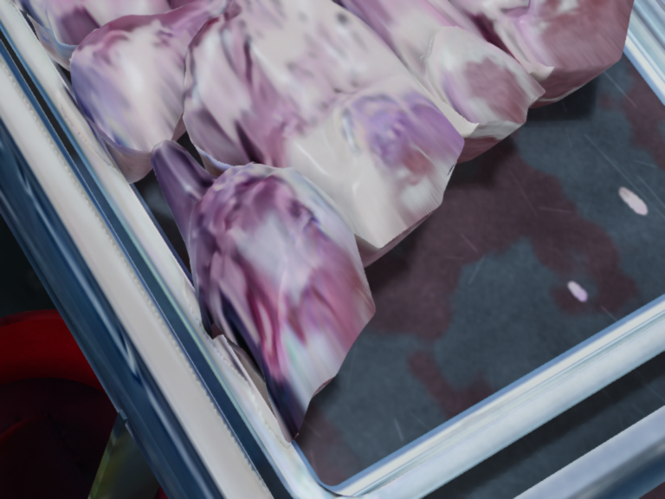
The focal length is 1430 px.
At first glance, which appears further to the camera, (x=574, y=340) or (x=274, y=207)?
(x=574, y=340)

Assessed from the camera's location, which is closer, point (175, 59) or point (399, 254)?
point (175, 59)

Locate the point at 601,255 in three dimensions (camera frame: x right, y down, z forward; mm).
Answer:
(162, 3, 863)

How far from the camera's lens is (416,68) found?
0.782 meters

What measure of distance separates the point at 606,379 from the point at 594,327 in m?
0.071

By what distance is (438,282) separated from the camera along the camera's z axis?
83.0 centimetres

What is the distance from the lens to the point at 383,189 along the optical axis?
740mm

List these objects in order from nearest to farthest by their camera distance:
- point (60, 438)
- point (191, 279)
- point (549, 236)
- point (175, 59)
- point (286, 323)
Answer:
point (286, 323)
point (175, 59)
point (191, 279)
point (549, 236)
point (60, 438)

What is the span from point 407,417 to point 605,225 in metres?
0.185

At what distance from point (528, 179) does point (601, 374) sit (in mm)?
151

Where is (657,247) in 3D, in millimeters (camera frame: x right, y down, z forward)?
(198, -1, 874)

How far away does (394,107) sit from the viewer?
0.757m

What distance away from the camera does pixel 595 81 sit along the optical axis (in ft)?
3.017

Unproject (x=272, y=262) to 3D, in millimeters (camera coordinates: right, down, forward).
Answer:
(-29, 7, 695)

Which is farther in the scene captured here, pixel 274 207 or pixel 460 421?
pixel 460 421

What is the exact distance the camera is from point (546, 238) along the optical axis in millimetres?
859

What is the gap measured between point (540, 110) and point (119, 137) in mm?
290

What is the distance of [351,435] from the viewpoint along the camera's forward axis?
77.7cm

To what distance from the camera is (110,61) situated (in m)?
0.733

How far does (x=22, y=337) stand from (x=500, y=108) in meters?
0.668

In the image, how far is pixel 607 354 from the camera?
2.566 feet

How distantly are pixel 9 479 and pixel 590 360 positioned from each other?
71.7 cm

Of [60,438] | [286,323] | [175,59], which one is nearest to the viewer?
[286,323]
